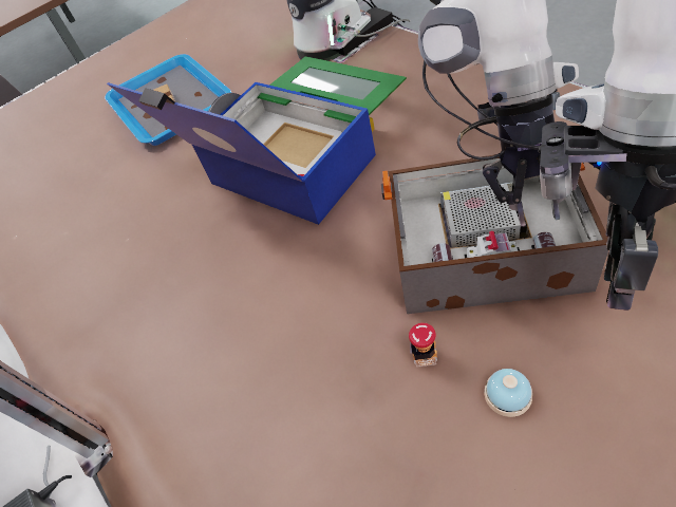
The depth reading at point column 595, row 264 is seventy-nine centimetres.
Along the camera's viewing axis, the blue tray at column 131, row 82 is one hundred forty-nine centimetres out.
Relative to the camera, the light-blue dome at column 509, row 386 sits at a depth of seventy-three centimetres.
